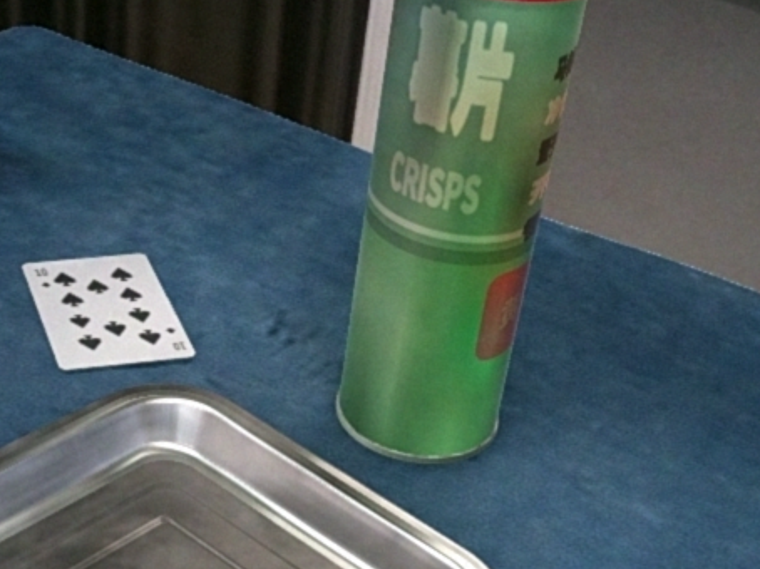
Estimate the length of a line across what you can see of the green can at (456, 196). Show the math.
True size ≈ 6.5 cm
Opposite edges: (368, 185), (542, 208)
Apparent size = sqrt((542 - 368)^2 + (208 - 185)^2) = 176 px
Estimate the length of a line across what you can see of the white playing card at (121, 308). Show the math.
True size ≈ 5.7 cm
Opposite edges: (40, 317), (170, 304)
Apparent size = sqrt((170 - 40)^2 + (317 - 304)^2) = 131 px
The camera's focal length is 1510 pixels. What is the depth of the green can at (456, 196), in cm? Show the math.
Depth = focal length * true size / apparent size = 1510 * 6.5 / 176 = 55.8 cm
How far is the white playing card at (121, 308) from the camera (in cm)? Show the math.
Depth = focal length * true size / apparent size = 1510 * 5.7 / 131 = 65.7 cm
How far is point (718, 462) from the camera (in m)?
0.643
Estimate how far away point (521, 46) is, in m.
0.508
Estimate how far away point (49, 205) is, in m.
0.729
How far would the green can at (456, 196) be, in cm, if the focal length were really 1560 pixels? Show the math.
Depth = focal length * true size / apparent size = 1560 * 6.5 / 176 = 57.6 cm
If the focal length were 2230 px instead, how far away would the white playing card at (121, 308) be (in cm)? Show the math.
Depth = focal length * true size / apparent size = 2230 * 5.7 / 131 = 97.0 cm
